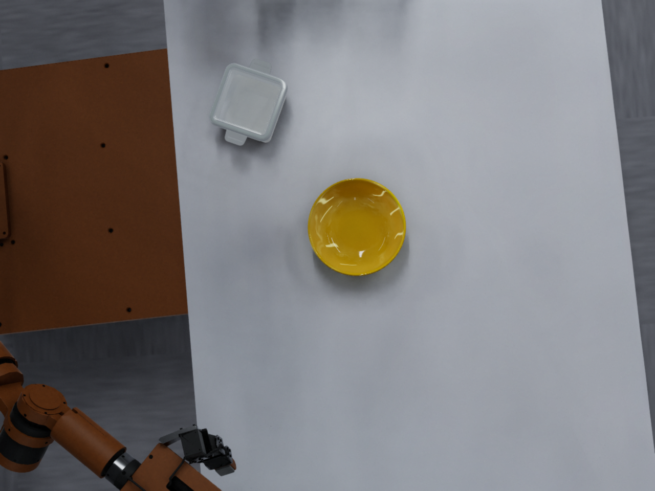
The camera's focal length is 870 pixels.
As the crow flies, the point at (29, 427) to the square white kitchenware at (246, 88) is 0.59 m.
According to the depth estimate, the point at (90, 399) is 2.17 m from the camera.
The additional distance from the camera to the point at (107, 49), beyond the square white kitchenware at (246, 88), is 0.88 m.
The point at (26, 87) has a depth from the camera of 1.91 m.
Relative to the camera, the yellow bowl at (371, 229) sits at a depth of 1.37 m.
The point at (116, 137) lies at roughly 1.89 m from the camera.
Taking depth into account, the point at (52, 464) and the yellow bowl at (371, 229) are 1.23 m apart.
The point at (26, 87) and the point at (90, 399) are 0.78 m apart.
